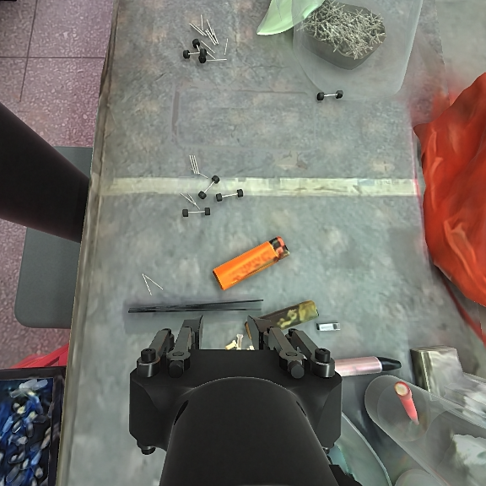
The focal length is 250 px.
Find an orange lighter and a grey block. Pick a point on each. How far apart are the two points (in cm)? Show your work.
Orange lighter: pixel (248, 268), depth ≈ 26.1 cm
Grey block: pixel (429, 378), depth ≈ 24.1 cm
Gap across the image ≈ 20.0 cm
Depth gap = 26.1 − 24.1 = 2.0 cm
Straight-line distance = √(gap across the image² + depth gap²) = √(20.0² + 2.0²) = 20.1 cm
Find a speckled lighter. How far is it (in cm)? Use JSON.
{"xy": [294, 319], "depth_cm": 25.4}
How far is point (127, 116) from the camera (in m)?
0.300
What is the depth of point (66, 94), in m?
1.139
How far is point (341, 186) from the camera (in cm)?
28.9
